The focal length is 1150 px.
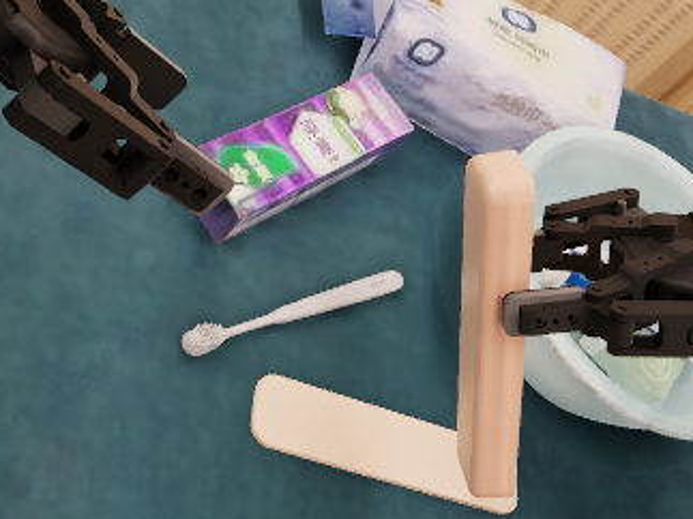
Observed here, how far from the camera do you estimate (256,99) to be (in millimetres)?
856

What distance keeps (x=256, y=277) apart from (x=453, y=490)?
194 mm

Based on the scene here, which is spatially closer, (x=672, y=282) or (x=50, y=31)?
(x=50, y=31)

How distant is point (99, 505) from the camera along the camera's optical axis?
25.40 inches

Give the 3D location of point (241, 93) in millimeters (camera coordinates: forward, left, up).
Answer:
(852, 77, 122)

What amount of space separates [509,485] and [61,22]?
1.122 feet

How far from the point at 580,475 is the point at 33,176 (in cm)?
43.4

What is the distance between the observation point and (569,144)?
879 millimetres

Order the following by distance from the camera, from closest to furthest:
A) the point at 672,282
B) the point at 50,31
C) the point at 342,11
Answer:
the point at 50,31
the point at 672,282
the point at 342,11

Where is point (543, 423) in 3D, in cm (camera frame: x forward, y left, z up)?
(83.7, -14.5, -12.1)

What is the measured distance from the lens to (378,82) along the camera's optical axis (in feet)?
2.852

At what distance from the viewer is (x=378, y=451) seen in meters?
0.749

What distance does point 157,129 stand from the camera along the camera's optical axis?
1.420 feet

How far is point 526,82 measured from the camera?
890mm

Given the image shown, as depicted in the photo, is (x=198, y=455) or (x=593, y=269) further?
(x=198, y=455)

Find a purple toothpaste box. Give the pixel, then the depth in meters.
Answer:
(252, 157), 0.772 meters

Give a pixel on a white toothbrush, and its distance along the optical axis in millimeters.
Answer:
(209, 337), 717 millimeters

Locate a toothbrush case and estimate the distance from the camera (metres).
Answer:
[488, 425], 0.593 metres

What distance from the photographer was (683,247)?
1.851ft

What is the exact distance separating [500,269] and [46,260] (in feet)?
0.990
